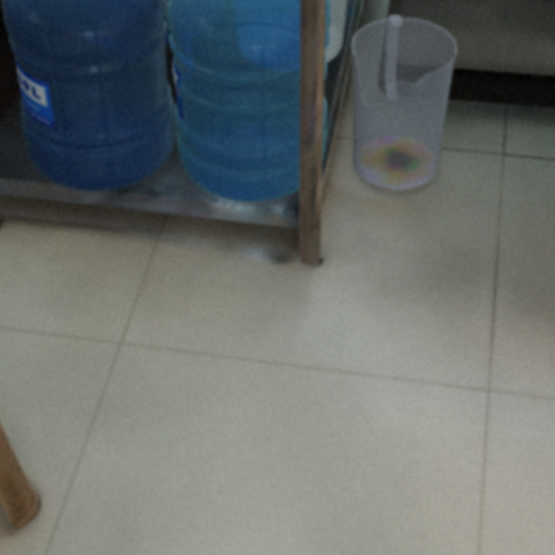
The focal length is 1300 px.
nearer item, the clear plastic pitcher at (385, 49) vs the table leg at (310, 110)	The table leg
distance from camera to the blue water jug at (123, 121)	216 centimetres
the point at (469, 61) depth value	245 centimetres
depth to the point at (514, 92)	248 centimetres
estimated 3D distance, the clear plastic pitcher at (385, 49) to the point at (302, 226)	41 centimetres
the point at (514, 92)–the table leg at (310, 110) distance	62 centimetres
